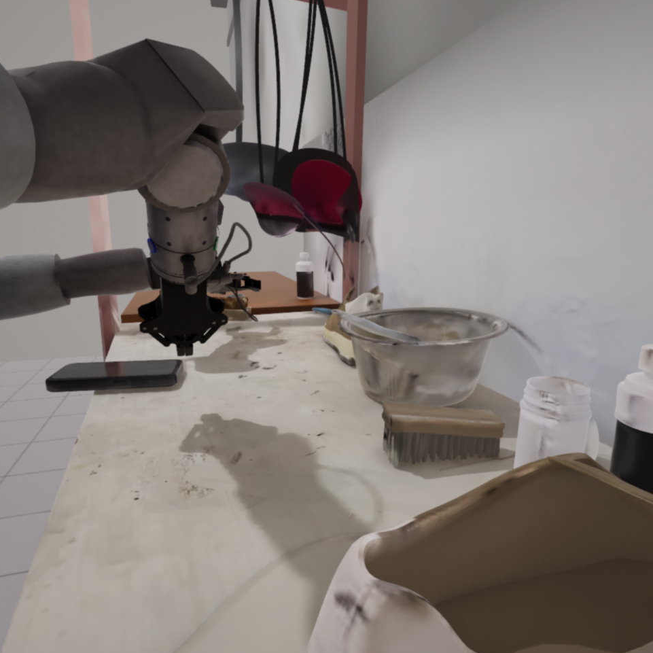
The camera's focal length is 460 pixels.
lens-to-point (x=52, y=174) distance = 0.214 m
depth of the hanging red pouch @ (x=319, y=198) = 0.996 m
point (x=7, y=292) distance from lens = 0.609 m
depth reading for the black white bottle @ (x=302, y=293) = 1.298 m
est. distance the wooden scrub brush @ (x=465, y=428) to the magenta grey oval shell @ (x=278, y=210) = 0.687 m
